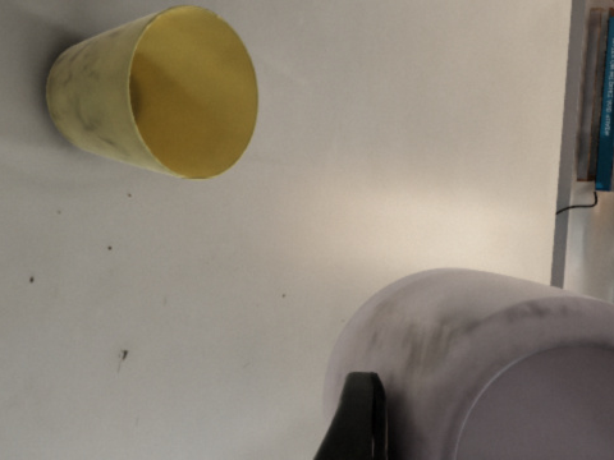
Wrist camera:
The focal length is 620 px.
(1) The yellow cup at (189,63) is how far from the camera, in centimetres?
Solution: 32.1 cm
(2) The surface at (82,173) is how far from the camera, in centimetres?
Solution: 33.2 cm
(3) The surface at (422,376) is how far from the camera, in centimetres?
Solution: 10.3 cm
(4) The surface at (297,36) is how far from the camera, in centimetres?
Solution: 44.7 cm
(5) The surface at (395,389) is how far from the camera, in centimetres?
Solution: 11.1 cm
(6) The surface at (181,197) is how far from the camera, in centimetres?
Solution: 38.3 cm
